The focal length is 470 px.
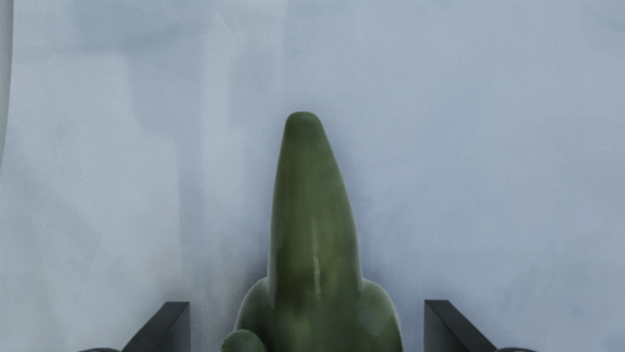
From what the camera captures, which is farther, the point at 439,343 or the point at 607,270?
the point at 607,270

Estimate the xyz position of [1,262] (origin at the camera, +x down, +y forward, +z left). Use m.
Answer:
(0.027, 0.149, 0.098)

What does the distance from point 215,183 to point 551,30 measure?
0.347ft

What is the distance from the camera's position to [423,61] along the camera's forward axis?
134 mm

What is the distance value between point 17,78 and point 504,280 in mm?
158

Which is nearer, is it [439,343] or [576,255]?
[439,343]

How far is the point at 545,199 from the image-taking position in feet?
0.47

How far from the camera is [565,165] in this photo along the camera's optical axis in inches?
5.60

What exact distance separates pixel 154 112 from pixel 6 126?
0.05 m

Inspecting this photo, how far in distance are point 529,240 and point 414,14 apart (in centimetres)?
7.7

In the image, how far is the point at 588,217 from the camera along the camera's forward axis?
0.477 feet

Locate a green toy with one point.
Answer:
(280, 316)

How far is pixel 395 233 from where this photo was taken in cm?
14.7

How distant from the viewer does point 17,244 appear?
5.81 inches

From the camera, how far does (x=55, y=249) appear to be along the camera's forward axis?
0.15m

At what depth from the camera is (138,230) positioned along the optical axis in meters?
0.14

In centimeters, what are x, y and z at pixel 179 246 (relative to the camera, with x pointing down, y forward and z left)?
(2.1, 14.5, 4.1)
